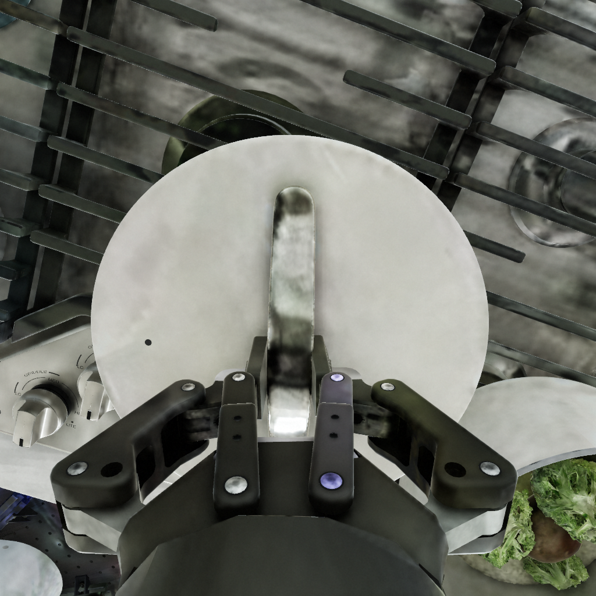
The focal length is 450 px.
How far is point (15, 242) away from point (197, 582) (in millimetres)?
403

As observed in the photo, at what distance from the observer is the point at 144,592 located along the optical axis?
0.079m

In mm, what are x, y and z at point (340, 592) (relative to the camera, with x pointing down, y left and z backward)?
(48, -7, -72)

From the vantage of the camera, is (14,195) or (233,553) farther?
(14,195)

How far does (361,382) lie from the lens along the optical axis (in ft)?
0.590

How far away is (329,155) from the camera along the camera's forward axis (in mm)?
202

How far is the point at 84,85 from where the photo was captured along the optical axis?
31.8 cm

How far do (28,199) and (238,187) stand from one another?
8.91 inches

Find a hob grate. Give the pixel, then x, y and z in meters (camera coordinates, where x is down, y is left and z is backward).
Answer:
(511, 49), at (-0.170, -0.146, -0.306)

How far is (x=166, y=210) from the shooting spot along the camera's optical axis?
209mm

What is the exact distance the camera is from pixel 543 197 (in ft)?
1.174

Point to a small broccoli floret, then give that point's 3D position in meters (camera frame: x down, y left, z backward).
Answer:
(543, 571), at (0.219, -0.197, -0.358)

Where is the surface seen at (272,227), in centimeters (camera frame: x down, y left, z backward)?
(-3.3, 1.2, -21.1)

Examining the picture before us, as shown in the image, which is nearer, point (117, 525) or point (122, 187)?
point (117, 525)

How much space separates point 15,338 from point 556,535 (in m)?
0.432

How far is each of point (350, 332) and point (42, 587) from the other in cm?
71.2

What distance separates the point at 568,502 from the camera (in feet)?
0.978

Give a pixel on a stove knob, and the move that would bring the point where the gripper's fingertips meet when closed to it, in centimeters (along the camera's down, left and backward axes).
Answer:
(42, 404), offset (6.2, 21.1, -15.8)

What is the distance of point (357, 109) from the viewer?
1.162 ft

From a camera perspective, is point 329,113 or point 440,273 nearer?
point 440,273
